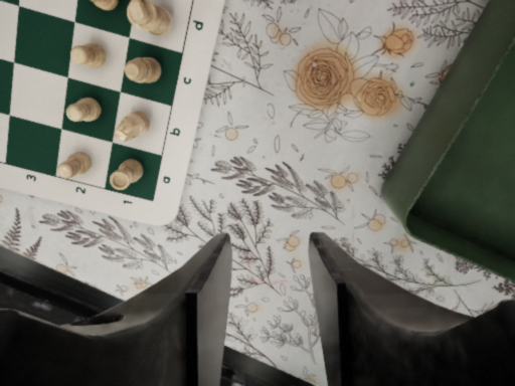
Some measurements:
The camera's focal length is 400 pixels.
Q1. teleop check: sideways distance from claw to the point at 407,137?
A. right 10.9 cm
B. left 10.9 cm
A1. A

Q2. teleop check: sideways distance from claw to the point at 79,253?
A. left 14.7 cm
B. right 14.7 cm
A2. A

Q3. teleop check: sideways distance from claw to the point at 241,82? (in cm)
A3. Left 1.4 cm.

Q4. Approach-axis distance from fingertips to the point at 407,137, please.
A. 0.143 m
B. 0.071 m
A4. A

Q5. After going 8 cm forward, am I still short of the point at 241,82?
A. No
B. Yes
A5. B

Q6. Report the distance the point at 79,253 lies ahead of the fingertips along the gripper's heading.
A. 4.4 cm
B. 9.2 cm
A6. B

